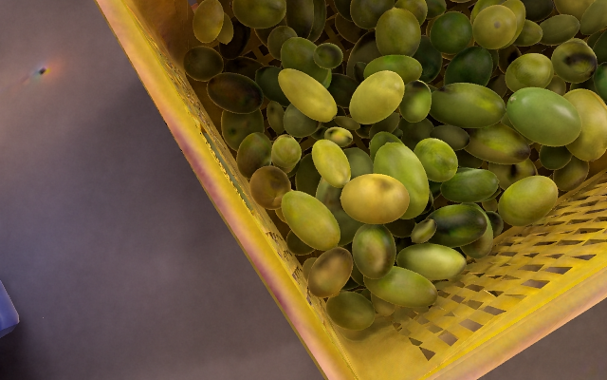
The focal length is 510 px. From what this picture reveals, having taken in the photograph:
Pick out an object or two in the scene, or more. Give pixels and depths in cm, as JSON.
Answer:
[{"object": "middling yellow-green fruit", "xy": [520, 204], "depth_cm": 45.9}, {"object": "green fruit", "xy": [558, 126], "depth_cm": 42.5}]

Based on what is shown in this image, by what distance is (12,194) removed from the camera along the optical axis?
539 millimetres

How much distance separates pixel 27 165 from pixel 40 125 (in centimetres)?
4.4

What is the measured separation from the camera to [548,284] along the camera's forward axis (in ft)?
0.968

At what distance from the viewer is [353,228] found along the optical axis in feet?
1.404

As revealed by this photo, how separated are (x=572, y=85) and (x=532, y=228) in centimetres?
15.0

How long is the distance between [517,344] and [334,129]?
223mm

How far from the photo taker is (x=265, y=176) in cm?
41.0

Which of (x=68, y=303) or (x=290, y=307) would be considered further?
(x=68, y=303)

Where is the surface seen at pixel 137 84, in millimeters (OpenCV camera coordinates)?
(-179, -114, 551)

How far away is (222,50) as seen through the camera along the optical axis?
49.7cm

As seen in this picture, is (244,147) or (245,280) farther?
(245,280)

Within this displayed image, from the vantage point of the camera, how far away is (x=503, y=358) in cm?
26.4

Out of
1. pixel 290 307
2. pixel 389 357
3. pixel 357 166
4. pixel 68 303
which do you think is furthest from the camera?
pixel 68 303

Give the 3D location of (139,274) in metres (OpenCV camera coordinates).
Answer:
(-0.169, 0.086, 0.528)

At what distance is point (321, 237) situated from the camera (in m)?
0.381

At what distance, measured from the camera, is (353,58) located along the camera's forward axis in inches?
19.56

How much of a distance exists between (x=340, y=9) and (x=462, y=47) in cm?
12.2
